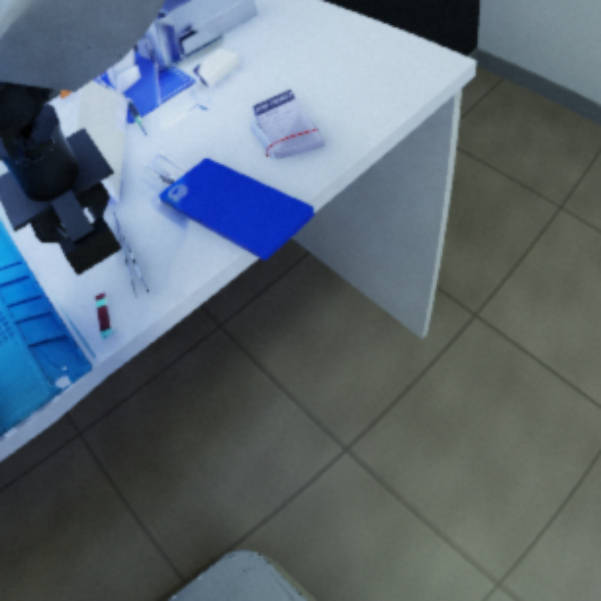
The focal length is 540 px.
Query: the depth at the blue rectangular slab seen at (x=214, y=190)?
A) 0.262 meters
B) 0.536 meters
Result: B
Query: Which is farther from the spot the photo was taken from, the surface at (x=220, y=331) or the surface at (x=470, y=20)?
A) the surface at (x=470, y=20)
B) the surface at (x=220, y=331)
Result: A
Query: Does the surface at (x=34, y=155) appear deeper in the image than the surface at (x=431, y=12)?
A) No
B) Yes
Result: A
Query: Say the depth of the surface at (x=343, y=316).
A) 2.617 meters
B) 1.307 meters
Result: B
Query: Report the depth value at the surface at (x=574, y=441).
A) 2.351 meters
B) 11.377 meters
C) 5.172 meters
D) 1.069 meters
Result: D
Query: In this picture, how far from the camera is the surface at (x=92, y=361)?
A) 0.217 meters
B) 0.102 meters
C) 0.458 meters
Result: C
